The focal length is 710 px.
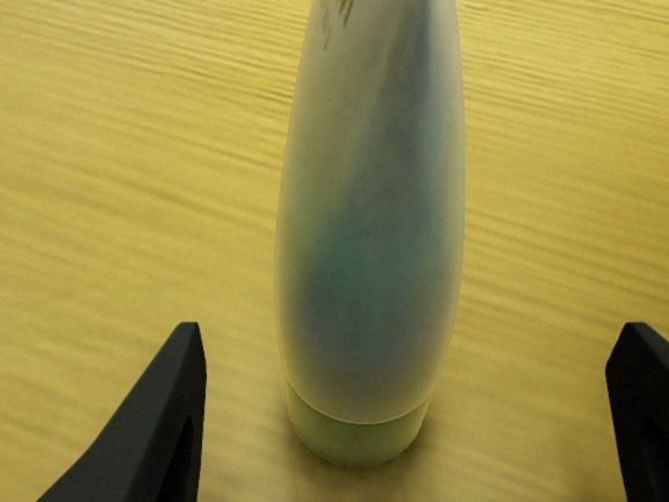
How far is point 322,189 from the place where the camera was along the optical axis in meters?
0.09

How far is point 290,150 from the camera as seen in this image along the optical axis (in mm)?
96

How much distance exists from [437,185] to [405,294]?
21mm

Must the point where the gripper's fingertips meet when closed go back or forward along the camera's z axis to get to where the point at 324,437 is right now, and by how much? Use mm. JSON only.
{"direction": "forward", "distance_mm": 22}

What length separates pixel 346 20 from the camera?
2.76 inches

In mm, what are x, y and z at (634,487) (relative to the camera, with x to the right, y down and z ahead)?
(49, 38, 116)

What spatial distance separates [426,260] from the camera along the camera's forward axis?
0.09 meters

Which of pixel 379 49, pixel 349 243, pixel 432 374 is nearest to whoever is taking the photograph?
pixel 379 49

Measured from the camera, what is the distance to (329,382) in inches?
4.79

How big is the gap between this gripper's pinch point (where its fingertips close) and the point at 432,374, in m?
0.009

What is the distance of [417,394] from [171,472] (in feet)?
0.15

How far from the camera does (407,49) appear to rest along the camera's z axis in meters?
0.06

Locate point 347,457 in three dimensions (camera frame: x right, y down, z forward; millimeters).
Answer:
(3, 43, 150)

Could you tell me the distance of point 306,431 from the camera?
151 mm

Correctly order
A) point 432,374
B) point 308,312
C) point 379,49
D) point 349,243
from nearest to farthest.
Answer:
point 379,49
point 349,243
point 308,312
point 432,374

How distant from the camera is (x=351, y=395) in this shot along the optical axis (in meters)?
0.12

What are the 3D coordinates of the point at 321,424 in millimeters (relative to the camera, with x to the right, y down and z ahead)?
(-3, 34, 141)

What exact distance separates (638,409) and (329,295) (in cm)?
5.5

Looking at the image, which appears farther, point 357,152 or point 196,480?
point 196,480

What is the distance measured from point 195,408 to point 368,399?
0.097 ft

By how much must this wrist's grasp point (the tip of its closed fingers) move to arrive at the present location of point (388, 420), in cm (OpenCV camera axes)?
(-0.3, 1.6, 1.1)

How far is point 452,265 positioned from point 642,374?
38 millimetres

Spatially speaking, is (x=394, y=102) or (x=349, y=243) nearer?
(x=394, y=102)

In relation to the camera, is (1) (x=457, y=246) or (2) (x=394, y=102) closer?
(2) (x=394, y=102)

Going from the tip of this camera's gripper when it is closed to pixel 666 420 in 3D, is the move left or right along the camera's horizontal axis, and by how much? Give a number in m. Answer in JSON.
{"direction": "right", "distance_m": 0.036}

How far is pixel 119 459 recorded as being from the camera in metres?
0.09
